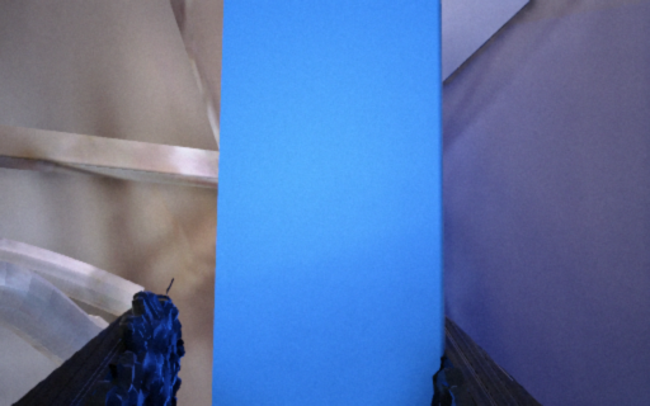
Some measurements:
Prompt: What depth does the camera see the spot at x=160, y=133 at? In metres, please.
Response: about 0.633 metres

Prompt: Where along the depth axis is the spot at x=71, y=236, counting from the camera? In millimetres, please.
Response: about 497 millimetres

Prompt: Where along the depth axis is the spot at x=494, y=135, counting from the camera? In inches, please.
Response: about 12.7 inches

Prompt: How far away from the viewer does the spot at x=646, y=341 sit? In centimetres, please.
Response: about 24.4 centimetres

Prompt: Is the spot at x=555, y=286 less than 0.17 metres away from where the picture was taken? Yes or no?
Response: no

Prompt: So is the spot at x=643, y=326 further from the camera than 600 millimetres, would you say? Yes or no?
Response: no

